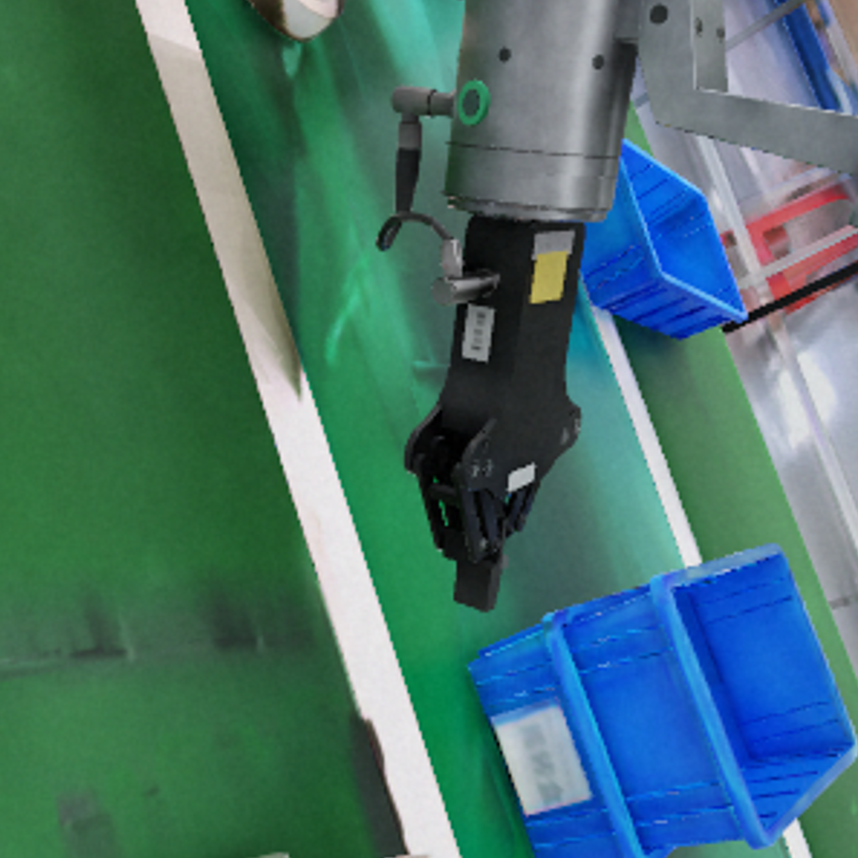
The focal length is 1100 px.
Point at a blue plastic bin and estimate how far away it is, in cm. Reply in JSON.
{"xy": [680, 691], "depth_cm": 53.2}
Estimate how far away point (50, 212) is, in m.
0.483
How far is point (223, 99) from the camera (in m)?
0.613
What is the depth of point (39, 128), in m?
0.495
